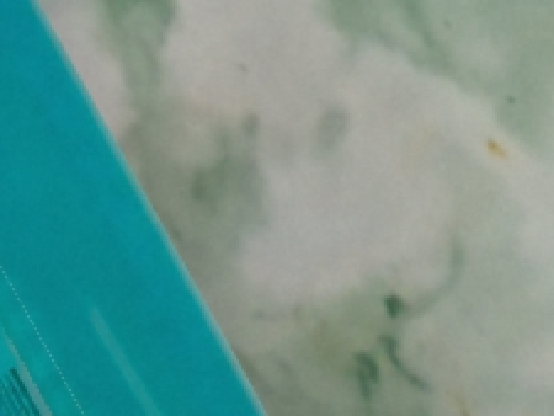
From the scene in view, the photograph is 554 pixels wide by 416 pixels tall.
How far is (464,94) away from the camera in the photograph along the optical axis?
22.0cm

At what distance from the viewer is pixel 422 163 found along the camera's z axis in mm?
220

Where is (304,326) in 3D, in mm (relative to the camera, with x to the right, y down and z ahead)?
(4, 18, 218)

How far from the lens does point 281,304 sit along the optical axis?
0.715 feet

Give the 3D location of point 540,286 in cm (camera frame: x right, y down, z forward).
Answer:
(4.0, 1.2, 22.0)

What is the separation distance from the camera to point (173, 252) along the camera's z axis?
0.116 meters

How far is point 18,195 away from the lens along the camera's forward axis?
110 mm

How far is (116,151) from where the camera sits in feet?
0.379

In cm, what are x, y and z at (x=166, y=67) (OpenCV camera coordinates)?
(-1.7, -2.1, 21.8)

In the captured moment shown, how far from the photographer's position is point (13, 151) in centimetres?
11.0

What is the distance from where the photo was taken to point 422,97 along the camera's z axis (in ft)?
0.722

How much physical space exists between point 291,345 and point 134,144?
1.51 inches

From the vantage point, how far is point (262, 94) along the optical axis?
0.718 ft

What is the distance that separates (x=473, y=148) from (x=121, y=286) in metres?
0.118
